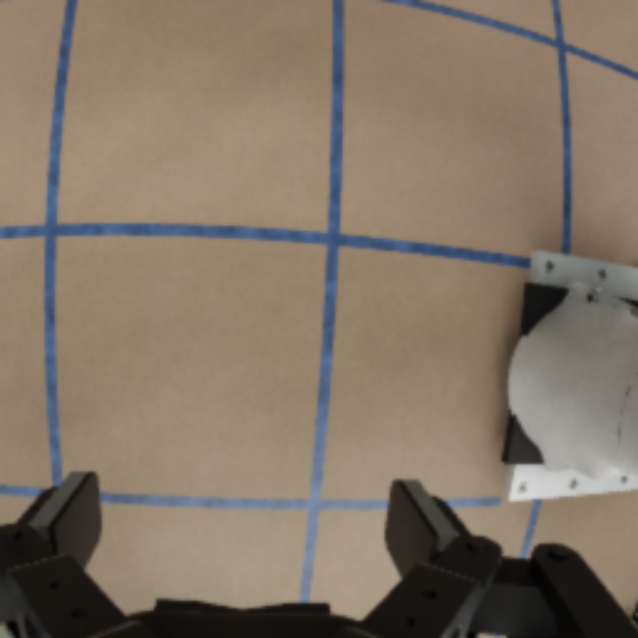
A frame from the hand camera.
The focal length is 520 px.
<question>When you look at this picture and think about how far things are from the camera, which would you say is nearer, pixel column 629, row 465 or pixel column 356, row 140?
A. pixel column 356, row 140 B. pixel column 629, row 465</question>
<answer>B</answer>
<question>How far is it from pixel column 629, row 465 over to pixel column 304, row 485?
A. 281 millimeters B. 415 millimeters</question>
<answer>A</answer>
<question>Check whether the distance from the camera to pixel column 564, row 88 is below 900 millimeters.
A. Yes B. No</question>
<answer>A</answer>
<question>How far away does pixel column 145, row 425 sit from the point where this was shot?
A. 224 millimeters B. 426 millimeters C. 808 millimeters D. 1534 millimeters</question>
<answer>B</answer>
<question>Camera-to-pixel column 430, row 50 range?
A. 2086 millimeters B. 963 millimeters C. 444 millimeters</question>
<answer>C</answer>
